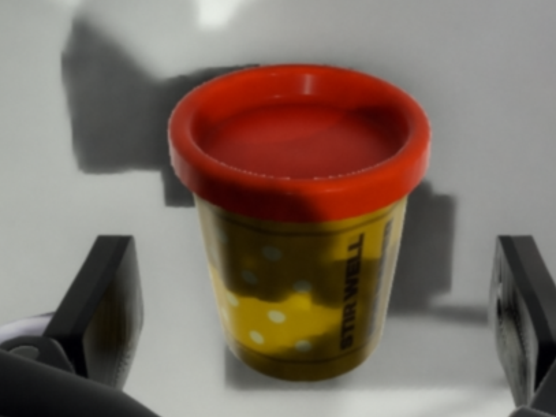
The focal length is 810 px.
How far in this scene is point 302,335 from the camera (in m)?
0.166

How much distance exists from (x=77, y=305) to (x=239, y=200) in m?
0.033

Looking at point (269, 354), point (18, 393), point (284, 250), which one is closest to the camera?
point (18, 393)

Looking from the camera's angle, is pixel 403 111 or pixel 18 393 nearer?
pixel 18 393

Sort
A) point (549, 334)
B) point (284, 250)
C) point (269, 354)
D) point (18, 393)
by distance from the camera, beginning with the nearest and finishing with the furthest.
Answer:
point (18, 393) → point (549, 334) → point (284, 250) → point (269, 354)

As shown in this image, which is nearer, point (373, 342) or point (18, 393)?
point (18, 393)

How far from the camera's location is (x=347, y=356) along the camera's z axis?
0.568 ft

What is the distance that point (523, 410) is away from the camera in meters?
0.103

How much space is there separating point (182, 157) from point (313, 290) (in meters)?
0.036

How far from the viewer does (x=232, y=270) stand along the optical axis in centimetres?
16.1

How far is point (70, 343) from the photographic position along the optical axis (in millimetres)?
131

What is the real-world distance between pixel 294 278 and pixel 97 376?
4.0cm

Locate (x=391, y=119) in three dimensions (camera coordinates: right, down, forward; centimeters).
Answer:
(2.4, -1.8, 16.9)

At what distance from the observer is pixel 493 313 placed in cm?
16.0

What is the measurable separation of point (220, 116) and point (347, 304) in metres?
0.048

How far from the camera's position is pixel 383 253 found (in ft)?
0.524

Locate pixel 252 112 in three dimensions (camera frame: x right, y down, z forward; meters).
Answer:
(-0.006, -0.021, 0.176)

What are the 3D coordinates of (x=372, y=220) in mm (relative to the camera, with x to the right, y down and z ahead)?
(18, 2, 151)

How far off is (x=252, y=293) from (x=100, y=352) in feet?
0.114

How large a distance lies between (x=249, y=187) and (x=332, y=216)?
15mm

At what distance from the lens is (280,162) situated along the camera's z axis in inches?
6.25

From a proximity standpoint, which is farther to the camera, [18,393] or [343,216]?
[343,216]

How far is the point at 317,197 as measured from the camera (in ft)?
0.457
